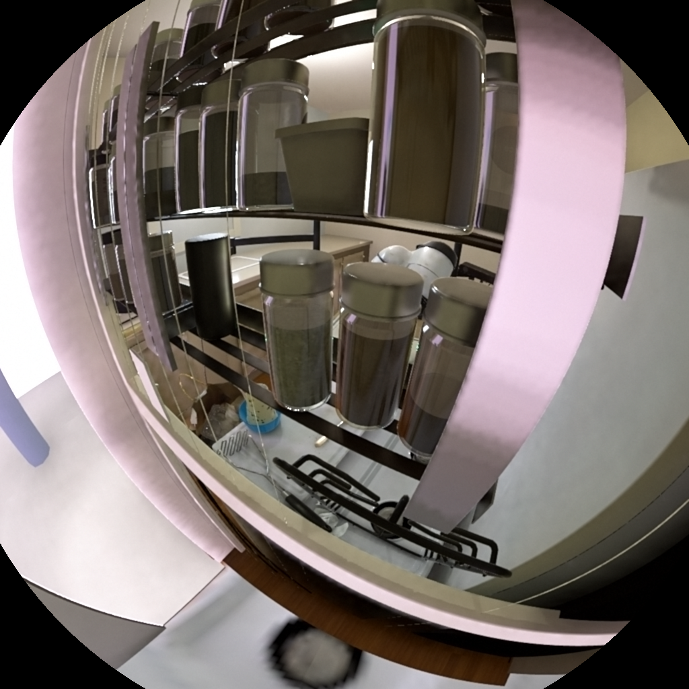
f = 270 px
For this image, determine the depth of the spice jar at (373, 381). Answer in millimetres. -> Looks like 146 mm.
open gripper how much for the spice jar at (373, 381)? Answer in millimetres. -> The spice jar at (373, 381): about 41 mm.
